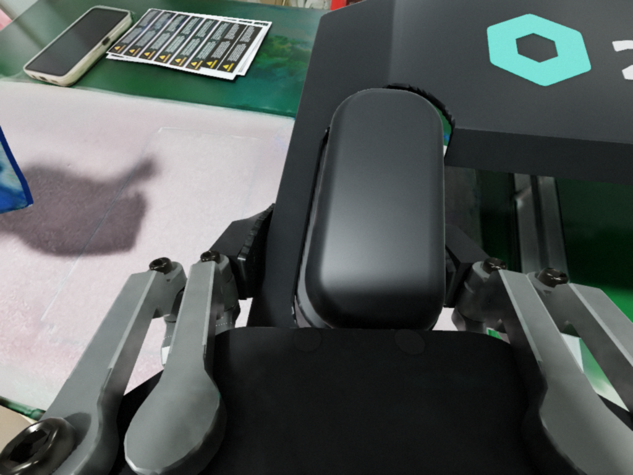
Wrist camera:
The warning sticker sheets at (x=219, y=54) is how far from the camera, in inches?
13.2 inches

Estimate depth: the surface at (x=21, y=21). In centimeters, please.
40.3 centimeters

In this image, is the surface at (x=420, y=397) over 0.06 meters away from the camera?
no

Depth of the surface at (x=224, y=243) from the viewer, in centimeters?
8.2 centimeters

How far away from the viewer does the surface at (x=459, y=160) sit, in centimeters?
9.3 centimeters

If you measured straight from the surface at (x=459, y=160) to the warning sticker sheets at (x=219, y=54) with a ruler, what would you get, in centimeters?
39.2 centimeters

